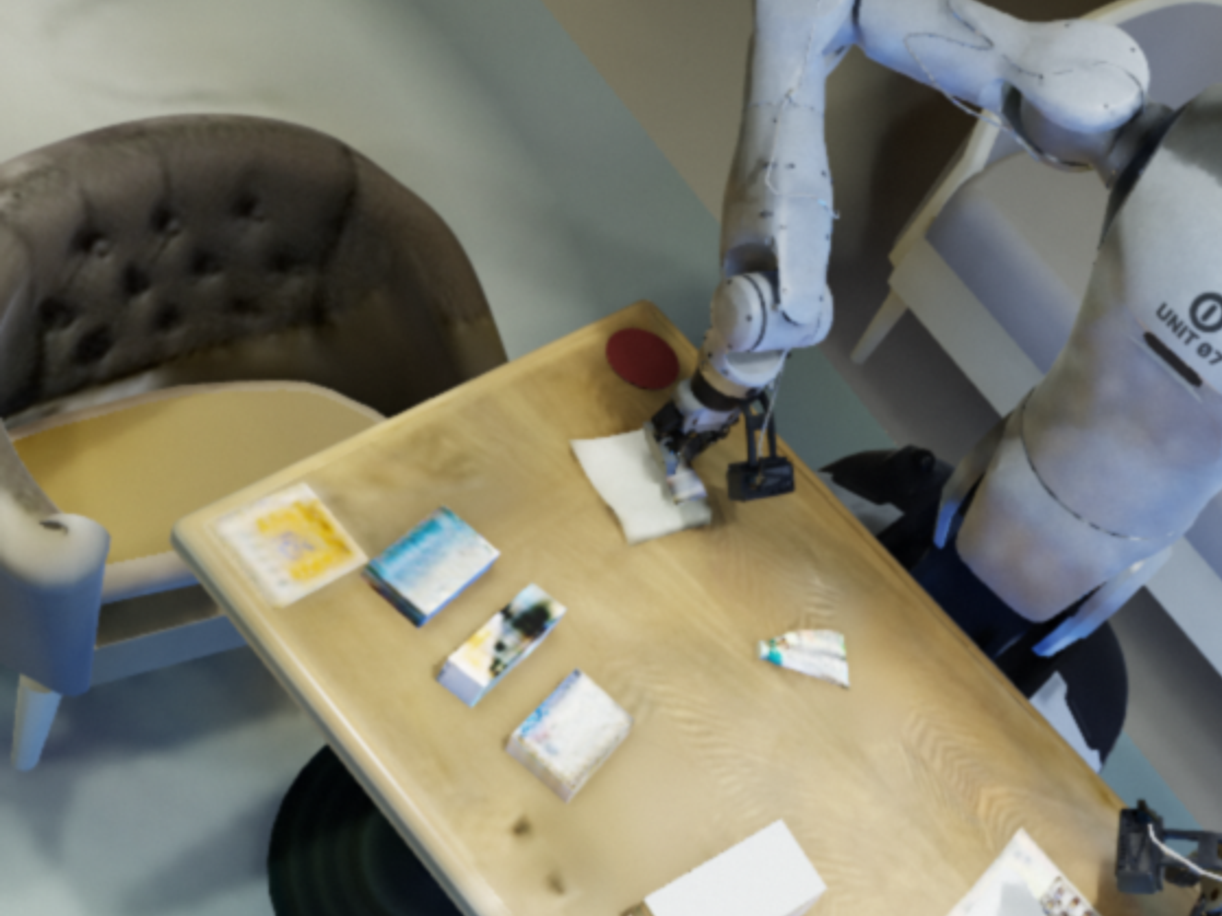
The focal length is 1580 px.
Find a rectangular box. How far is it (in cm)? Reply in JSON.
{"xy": [475, 678], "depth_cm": 140.5}
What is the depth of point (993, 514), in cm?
172.1
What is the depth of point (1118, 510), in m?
1.630
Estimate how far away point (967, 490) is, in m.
1.817
